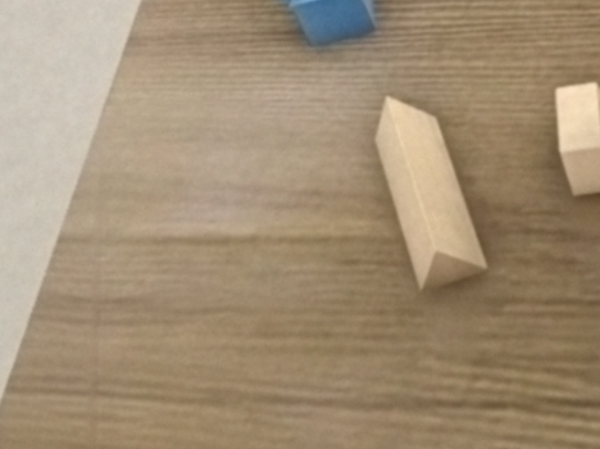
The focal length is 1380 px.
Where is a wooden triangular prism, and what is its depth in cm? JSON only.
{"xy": [441, 222], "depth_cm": 50.1}
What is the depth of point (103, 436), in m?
0.51
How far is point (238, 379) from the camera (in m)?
0.51
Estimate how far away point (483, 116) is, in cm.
54.4
